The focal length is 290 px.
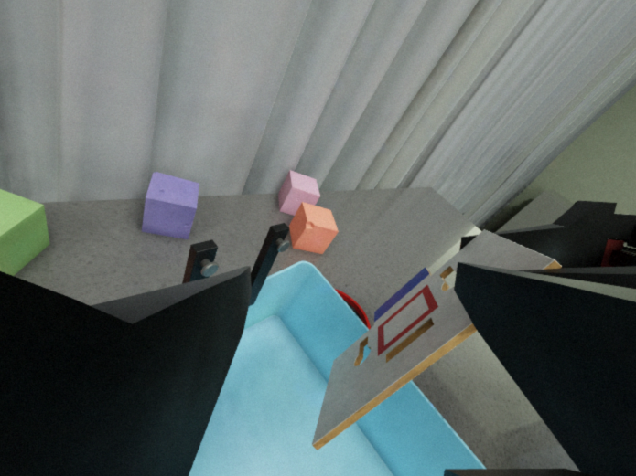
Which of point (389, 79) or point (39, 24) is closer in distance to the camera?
point (39, 24)

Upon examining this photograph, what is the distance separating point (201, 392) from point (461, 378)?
1.744 ft

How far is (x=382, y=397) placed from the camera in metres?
0.129

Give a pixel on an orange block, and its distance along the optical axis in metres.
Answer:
(318, 222), 0.498 metres

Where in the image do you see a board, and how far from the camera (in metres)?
[411, 311], 0.169 metres

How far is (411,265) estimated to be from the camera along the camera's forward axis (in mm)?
663

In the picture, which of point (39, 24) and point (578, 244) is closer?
point (578, 244)

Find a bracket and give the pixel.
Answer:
(257, 280)

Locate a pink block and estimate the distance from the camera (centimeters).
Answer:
(305, 187), 56.0 centimeters

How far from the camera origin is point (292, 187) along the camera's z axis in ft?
1.777

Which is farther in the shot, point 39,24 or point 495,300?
point 39,24

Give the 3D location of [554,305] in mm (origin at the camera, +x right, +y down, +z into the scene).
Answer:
(50, 14, 64)

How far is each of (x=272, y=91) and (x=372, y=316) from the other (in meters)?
0.388

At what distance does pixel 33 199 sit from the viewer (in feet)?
1.192

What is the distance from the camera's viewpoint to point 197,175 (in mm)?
469

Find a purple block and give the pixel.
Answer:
(175, 194)

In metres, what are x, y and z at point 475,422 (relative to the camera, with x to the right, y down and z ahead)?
(0.228, 0.268, 0.431)

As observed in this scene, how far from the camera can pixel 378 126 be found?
26.79 inches

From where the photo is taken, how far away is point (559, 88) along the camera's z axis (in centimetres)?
119.6

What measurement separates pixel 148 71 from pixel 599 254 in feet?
1.416

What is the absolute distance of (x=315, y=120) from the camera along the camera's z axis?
532mm

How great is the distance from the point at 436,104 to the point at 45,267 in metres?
0.838
